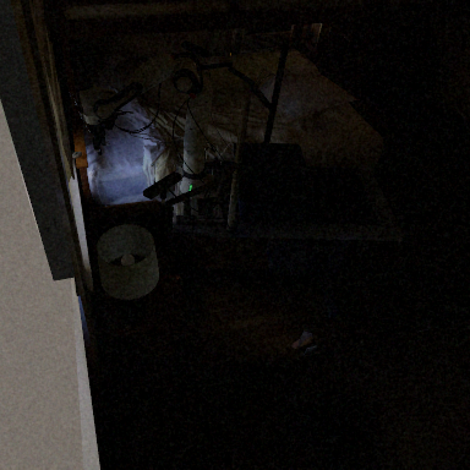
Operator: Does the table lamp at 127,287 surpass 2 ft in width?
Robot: No.
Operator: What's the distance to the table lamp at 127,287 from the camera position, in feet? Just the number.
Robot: 6.0
